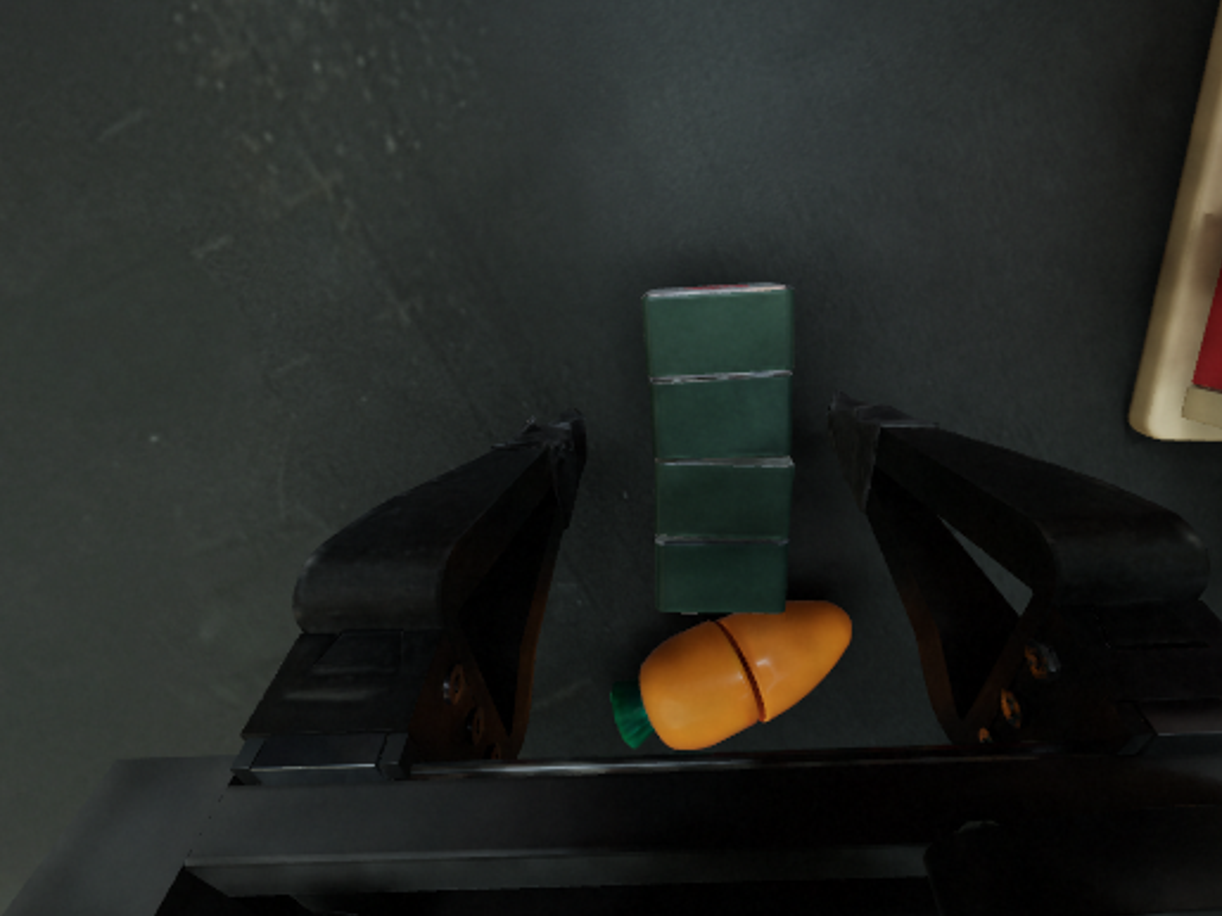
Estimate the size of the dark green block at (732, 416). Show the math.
Real size ≈ 3.6 cm
Edges: (650, 418), (792, 415)
Apparent size = sqrt((792 - 650)^2 + (418 - 415)^2) = 142 px
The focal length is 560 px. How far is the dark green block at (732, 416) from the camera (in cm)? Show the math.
Depth = focal length * real size / apparent size = 560 * 3.6 / 142 = 14.2 cm
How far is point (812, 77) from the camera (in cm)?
15.8
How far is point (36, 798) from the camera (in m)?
0.225
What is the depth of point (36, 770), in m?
0.222
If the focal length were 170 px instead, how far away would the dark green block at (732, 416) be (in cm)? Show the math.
Depth = focal length * real size / apparent size = 170 * 3.6 / 142 = 4.3 cm
